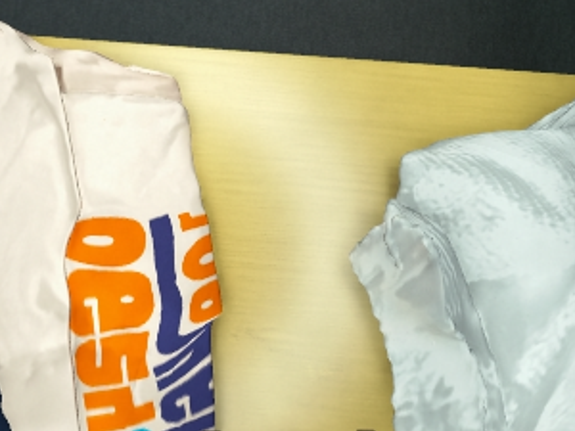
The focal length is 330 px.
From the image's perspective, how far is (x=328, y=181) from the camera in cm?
24.3

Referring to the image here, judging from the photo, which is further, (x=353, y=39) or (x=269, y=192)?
(x=353, y=39)

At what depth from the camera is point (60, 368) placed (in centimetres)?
22.9

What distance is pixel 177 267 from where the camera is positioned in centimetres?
23.3

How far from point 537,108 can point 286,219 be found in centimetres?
20.7

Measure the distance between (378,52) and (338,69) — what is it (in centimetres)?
86.9

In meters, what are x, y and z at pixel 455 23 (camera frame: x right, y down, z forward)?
(0.520, -0.595, 0.979)

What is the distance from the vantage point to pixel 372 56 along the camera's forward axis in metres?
0.982

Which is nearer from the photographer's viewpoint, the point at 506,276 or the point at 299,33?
the point at 506,276

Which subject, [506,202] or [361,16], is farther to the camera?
[361,16]

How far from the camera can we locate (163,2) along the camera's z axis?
0.999 m

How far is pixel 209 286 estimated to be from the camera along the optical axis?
23.6 centimetres

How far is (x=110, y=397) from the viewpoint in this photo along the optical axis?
0.759 ft

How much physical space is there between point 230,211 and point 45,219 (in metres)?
0.125

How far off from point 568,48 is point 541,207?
118.1 cm

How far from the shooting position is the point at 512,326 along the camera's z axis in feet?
0.630

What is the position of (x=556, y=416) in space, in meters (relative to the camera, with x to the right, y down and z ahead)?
(0.166, 0.123, 0.207)
